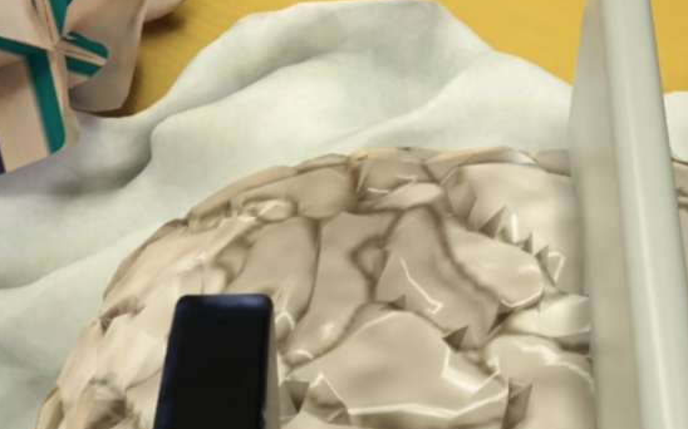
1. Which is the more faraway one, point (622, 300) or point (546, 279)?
Point (546, 279).
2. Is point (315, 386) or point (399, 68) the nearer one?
Point (315, 386).
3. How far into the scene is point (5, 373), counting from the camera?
15.2 in.
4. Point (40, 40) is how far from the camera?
14.4 in.
